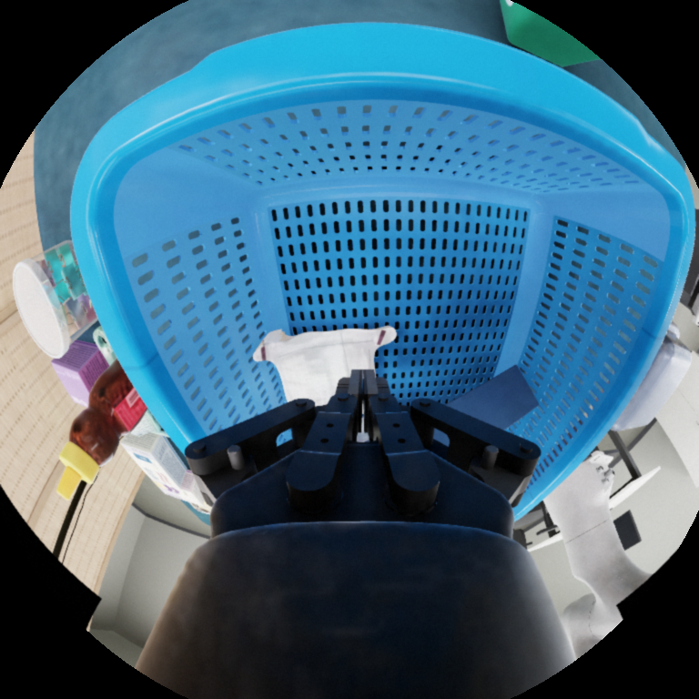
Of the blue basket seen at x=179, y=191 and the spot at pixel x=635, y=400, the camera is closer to the blue basket seen at x=179, y=191.
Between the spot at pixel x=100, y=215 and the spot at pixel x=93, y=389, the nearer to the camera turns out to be the spot at pixel x=100, y=215.
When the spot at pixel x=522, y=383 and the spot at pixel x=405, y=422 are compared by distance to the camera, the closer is the spot at pixel x=405, y=422.
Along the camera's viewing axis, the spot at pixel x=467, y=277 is one hundred sixty-three millimetres out.
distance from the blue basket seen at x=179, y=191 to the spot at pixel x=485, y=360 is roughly two hundred thirty-six millimetres
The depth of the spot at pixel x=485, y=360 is two hundred five millimetres.
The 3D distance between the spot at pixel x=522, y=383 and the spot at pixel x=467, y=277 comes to ninety-two millimetres.
